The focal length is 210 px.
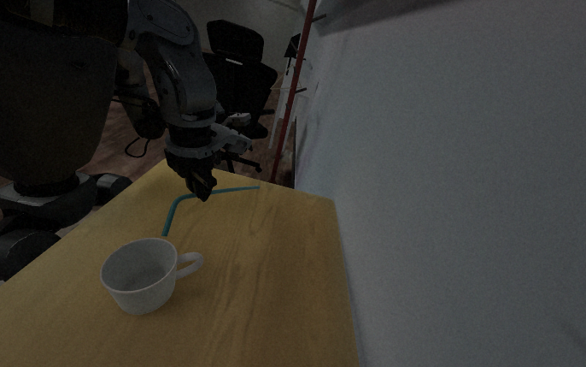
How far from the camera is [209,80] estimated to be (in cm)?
23.3

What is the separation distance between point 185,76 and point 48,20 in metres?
0.092

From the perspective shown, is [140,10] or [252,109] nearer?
[140,10]

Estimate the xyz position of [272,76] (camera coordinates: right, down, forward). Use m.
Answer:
(-0.169, -0.752, 1.449)

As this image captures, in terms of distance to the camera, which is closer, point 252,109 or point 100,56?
point 100,56

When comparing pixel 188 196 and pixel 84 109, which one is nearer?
pixel 188 196

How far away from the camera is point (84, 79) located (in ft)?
1.192

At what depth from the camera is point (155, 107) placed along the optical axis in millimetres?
574

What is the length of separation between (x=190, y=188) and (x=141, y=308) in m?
0.209

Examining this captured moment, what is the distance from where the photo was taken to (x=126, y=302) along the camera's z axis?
0.321 metres

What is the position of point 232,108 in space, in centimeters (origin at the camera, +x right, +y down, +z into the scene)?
(-47.5, -56.7, 156.2)

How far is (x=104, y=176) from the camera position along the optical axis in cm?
61.8

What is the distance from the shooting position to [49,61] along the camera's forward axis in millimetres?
313

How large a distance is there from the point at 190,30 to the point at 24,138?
350 millimetres

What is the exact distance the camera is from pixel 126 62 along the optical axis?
45.4 cm

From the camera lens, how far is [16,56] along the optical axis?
282 millimetres

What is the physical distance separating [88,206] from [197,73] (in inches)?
22.06
